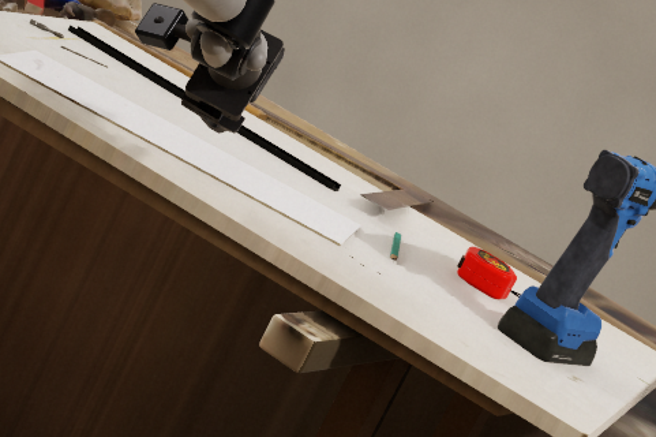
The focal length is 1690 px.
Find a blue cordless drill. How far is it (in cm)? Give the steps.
Position in the image: (644, 185)
Opposite edges: (549, 329), (649, 162)
Size in pixels = √((649 − 549)² + (329 − 162)²) = 195 px
Real size ≈ 21.1 cm
Depth = focal length × real size ÷ size in pixels = 1690 × 21.1 ÷ 195 = 182.9 cm
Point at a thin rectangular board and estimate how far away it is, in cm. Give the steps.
Position in the image: (281, 197)
Opposite edges: (12, 53), (350, 236)
Size in pixels = √((350 − 12)² + (236 − 53)²) = 384 px
Real size ≈ 45.4 cm
Depth = focal length × real size ÷ size in pixels = 1690 × 45.4 ÷ 384 = 199.8 cm
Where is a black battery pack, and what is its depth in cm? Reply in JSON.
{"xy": [521, 324], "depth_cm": 184.8}
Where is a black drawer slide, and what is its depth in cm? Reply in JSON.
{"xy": [111, 53], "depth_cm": 225.7}
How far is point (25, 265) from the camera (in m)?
2.868
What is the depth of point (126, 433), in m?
2.763
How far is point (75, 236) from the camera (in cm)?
282.2
